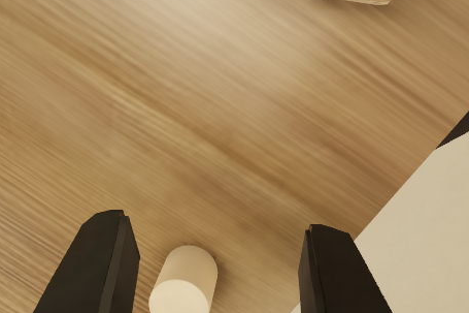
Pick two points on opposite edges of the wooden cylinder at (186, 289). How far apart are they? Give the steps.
True span ≈ 2.7 cm
Edge pixels: (155, 282), (212, 296)
Span in the image = √((212 - 155)² + (296 - 282)²) = 59 px
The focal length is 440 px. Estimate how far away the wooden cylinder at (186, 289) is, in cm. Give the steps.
Distance from the camera = focal length · true span / span in the image = 440 · 2.7 / 59 = 20.1 cm
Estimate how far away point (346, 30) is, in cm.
18.8
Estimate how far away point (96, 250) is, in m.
0.106
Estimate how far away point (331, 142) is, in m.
0.202
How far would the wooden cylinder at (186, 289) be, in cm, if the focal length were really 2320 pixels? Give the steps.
Distance from the camera = focal length · true span / span in the image = 2320 · 2.7 / 59 = 106.2 cm
